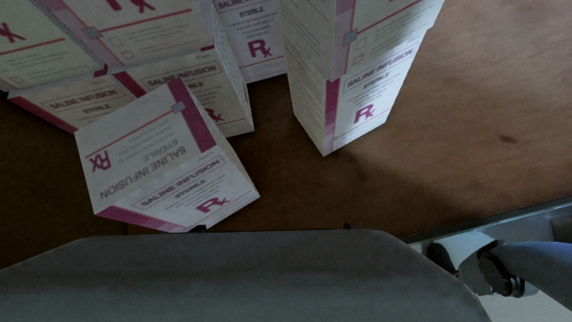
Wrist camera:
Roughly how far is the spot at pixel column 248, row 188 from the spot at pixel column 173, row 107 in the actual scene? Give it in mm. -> approximately 89 mm
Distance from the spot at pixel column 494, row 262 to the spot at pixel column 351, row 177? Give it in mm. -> approximately 494 mm
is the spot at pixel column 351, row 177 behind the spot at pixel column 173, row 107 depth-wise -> yes
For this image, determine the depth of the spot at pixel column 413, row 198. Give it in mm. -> approximately 223 mm
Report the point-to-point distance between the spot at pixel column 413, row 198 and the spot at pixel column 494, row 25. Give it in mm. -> approximately 241 mm
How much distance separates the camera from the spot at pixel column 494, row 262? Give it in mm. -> approximately 503 mm
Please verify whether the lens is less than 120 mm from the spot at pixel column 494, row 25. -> no
